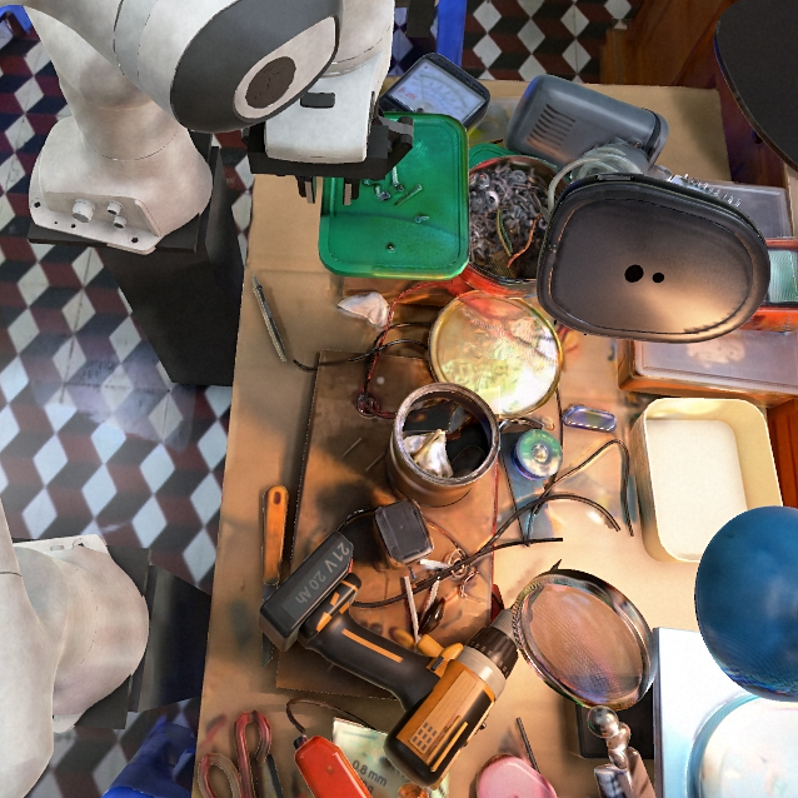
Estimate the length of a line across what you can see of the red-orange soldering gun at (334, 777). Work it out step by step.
Actual size ≈ 4.0 cm
Opposite edges: (312, 792), (352, 766)
Size in pixels = √((352 − 312)² + (792 − 766)²) = 48 px
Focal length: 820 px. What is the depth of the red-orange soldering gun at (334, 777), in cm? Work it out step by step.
Depth = focal length × actual size / size in pixels = 820 × 4.0 / 48 = 68.3 cm
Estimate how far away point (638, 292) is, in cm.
65.4
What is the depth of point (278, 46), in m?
0.406
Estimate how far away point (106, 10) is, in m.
0.417
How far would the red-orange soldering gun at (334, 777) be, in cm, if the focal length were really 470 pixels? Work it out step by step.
Depth = focal length × actual size / size in pixels = 470 × 4.0 / 48 = 39.2 cm
